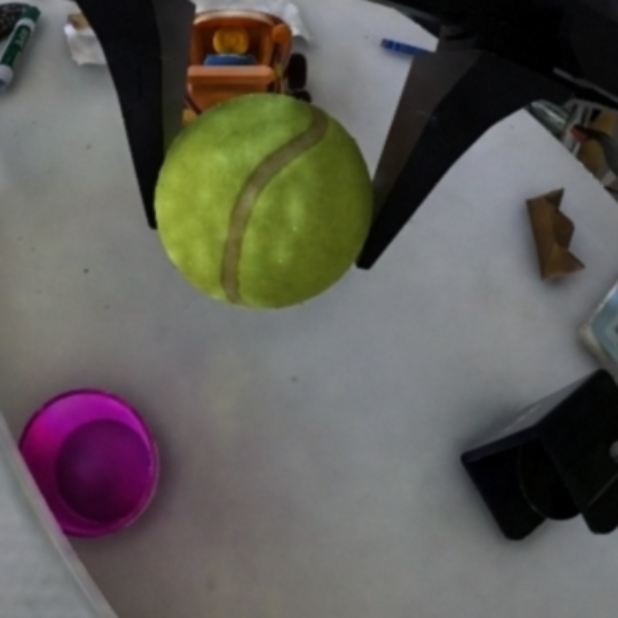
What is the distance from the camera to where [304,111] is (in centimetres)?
11.2

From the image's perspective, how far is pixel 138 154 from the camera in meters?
0.116

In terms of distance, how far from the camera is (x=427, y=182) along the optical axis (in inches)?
4.84

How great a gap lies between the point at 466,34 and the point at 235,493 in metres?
0.189

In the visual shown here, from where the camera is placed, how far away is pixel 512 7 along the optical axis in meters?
0.104

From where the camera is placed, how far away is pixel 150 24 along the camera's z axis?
0.091m

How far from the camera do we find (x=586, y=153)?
703 millimetres

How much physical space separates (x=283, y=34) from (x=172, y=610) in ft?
0.996

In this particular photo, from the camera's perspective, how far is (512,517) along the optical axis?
19.6cm

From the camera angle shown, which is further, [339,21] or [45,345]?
[339,21]

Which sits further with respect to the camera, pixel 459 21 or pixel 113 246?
pixel 113 246

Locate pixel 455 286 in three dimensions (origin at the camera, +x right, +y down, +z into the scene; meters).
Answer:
(0.081, -0.013, 0.254)

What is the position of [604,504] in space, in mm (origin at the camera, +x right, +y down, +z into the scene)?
(109, 70, 139)

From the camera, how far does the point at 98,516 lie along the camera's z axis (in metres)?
0.173

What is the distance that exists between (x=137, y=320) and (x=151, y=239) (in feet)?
0.155

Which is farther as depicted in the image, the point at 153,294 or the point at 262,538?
the point at 153,294

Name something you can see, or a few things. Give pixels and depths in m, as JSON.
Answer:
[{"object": "green tennis ball", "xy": [307, 204], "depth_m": 0.107}, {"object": "green white marker", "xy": [18, 36], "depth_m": 0.293}, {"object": "black clamp", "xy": [591, 426], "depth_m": 0.152}]

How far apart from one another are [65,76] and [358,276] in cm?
26.8
